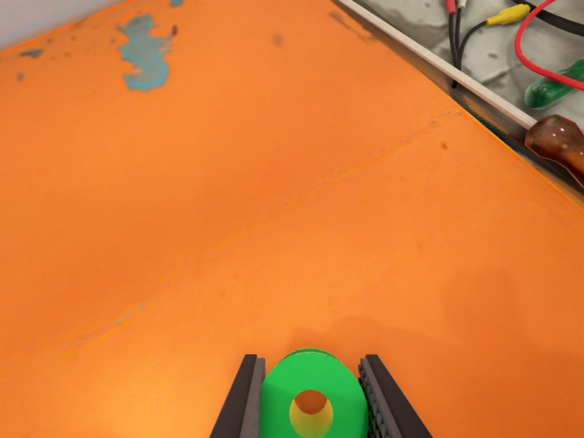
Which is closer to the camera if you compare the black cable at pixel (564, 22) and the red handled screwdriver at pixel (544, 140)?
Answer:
The red handled screwdriver.
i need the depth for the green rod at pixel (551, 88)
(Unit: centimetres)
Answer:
Roughly 18.7 cm.
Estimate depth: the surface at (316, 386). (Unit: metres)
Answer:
Roughly 0.096 m.
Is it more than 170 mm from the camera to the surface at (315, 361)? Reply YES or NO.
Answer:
NO.
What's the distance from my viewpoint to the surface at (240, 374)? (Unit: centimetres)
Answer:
Roughly 9.9 cm.
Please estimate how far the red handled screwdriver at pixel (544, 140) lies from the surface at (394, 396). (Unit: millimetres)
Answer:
Roughly 173 mm.
